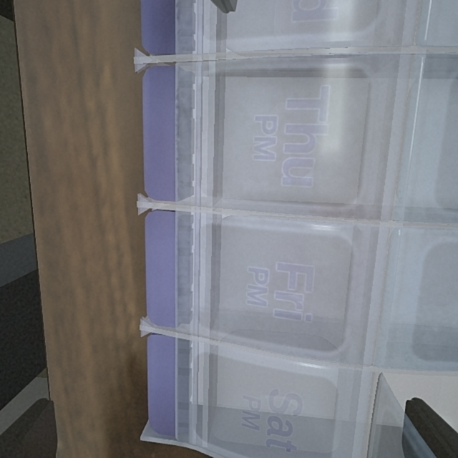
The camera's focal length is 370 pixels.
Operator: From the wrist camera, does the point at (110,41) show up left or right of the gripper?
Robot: Should be left.
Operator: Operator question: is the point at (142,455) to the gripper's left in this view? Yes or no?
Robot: yes
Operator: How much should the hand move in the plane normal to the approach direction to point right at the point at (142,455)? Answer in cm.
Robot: Shift 2.9cm left and 4.4cm down.
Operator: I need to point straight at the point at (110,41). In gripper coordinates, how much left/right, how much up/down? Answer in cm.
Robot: It's 3.1cm left and 8.4cm up.
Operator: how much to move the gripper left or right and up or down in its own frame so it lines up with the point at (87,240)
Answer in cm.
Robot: Go 4.2cm left and 3.0cm up.
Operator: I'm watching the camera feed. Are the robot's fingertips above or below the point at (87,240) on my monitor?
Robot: The robot's fingertips appear below the point at (87,240) in the picture.
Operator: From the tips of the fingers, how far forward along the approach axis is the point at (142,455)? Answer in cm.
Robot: Something like 3.8cm.
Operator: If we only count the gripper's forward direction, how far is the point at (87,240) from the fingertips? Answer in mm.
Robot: 39mm.
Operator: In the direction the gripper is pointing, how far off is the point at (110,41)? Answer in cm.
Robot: The point at (110,41) is 3.7cm ahead.
